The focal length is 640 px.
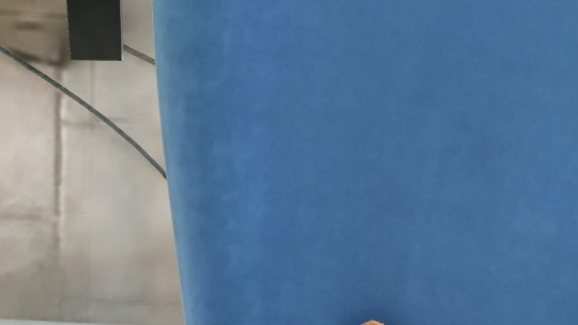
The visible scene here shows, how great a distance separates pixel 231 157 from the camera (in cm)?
16.9

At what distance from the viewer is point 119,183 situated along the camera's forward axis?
1054 mm

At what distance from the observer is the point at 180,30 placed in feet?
0.544

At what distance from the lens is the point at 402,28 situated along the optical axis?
168 mm

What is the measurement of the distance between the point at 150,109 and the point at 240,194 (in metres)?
0.903

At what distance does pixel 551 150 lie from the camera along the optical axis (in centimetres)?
17.6

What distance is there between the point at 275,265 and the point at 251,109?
43 millimetres

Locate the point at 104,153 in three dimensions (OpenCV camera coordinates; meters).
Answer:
(-0.308, -0.016, 1.043)

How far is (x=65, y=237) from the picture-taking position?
1.055 m

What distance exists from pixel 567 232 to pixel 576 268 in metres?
0.011

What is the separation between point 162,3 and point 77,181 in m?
0.935

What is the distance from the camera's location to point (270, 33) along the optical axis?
0.165 m

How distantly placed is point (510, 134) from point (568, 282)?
4.5 centimetres

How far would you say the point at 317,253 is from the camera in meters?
0.175

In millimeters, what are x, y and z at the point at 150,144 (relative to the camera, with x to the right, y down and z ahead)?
(-232, -30, 1052)

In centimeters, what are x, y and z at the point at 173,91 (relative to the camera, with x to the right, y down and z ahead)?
(-3.1, -1.9, 17.0)

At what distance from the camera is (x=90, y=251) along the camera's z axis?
1065 mm

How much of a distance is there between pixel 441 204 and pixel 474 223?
11mm
